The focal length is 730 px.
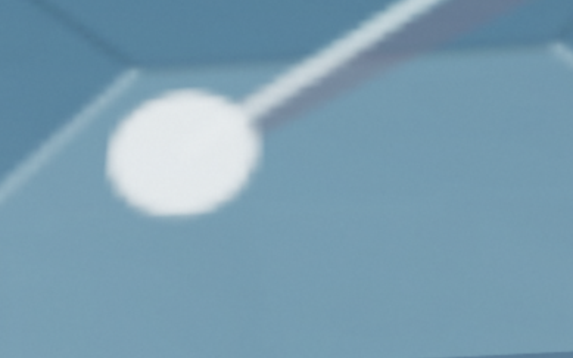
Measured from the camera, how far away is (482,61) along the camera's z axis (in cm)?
6.0

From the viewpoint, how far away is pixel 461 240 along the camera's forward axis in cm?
5.4

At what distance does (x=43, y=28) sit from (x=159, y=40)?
0.011m

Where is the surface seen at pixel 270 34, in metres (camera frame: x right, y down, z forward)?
(-0.001, -0.012, 0.062)

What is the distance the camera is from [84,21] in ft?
0.211

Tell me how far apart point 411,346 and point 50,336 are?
26mm

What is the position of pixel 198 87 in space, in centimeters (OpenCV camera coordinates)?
(-0.7, -0.8, 6.1)

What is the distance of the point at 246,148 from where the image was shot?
0.191ft

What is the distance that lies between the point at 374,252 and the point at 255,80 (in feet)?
0.058

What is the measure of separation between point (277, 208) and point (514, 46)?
0.024 metres

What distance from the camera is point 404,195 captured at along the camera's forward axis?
0.056 meters

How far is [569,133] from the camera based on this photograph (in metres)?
0.057

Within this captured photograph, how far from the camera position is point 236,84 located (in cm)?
6.1

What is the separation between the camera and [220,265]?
5.4cm

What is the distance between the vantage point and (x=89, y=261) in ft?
0.182

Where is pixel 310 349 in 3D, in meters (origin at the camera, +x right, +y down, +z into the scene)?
(0.002, 0.012, 0.052)
